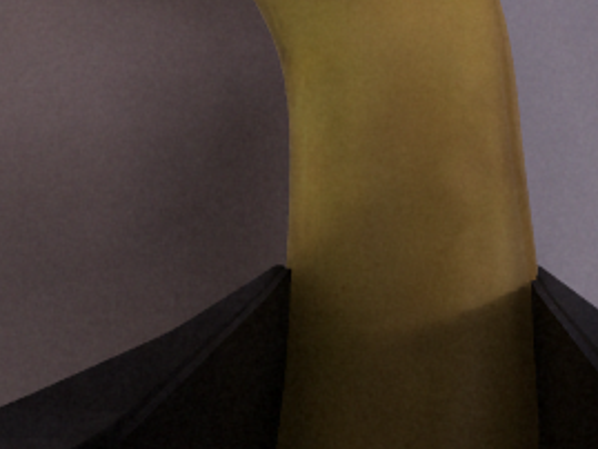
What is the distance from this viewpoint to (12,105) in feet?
0.77

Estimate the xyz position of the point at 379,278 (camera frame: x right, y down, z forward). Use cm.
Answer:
(1.1, 0.7, 11.3)

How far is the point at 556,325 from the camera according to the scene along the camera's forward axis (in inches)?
3.71

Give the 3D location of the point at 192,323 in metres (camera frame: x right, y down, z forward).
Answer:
(-0.011, 0.011, 0.096)

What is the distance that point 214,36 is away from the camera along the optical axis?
0.809ft

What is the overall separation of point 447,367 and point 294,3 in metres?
0.06

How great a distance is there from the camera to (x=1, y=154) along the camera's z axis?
0.765 feet

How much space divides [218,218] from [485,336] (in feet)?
0.46

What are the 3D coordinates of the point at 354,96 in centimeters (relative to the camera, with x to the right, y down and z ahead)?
(0.8, -1.9, 12.0)

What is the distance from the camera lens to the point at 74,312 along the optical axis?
232 mm

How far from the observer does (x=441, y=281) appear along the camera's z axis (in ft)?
0.36

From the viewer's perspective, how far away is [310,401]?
4.60 inches

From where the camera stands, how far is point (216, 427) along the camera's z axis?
9.1cm

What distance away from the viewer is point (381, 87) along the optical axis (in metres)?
0.12
